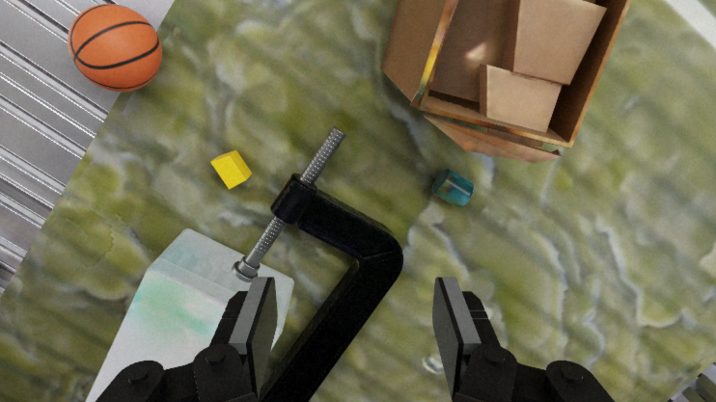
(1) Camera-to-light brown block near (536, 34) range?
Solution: Close to 0.252 m.
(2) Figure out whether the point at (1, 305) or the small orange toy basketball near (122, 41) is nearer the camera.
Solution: The small orange toy basketball near (122, 41), by the look of it.
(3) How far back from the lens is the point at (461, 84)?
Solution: Around 0.279 m.
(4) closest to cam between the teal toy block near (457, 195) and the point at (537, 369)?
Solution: I'd say the point at (537, 369).
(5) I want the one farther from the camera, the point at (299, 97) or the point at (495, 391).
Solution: The more distant is the point at (299, 97).
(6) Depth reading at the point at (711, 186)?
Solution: Estimated at 0.409 m.
